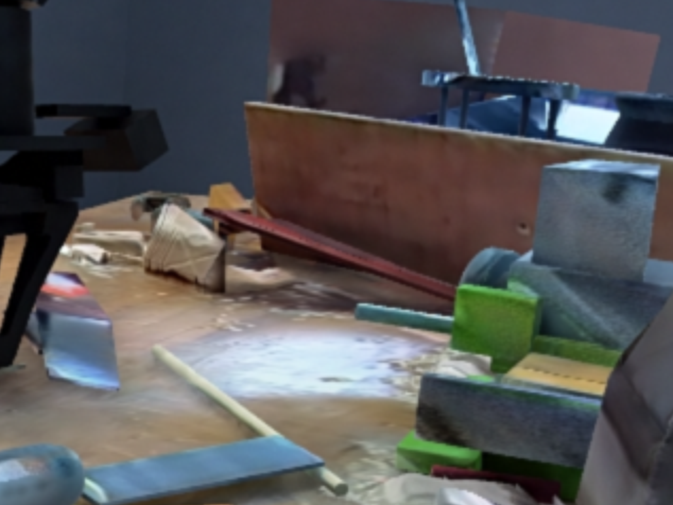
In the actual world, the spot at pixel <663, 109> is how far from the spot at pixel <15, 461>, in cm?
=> 49.4
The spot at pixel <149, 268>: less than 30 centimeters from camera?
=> No.
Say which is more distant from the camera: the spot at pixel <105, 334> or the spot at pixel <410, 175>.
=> spot at pixel <410, 175>
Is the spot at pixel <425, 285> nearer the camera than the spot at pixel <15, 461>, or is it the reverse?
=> spot at pixel <15, 461>
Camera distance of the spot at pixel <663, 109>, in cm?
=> 73.1
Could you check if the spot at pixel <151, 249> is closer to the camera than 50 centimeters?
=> No.
